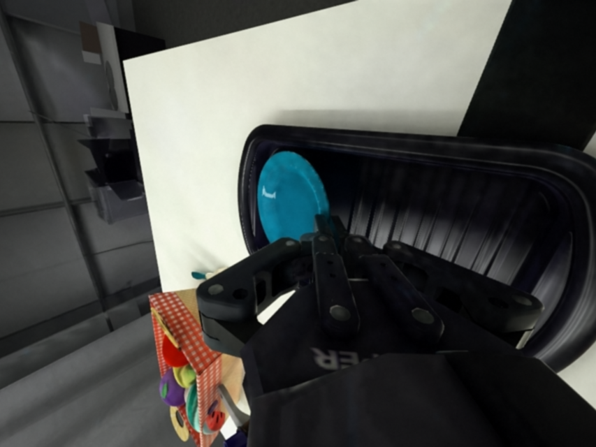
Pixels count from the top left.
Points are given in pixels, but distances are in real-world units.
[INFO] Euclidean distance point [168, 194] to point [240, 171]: 30.9 centimeters.
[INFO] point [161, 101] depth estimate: 37.9 centimeters.
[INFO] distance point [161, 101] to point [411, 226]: 43.0 centimeters.
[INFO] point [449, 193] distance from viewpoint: 15.5 centimeters.
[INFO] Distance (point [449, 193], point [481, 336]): 10.0 centimeters.
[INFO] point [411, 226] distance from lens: 17.5 centimeters.
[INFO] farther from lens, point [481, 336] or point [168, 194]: Point [168, 194].
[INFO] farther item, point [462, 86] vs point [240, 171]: Point [240, 171].
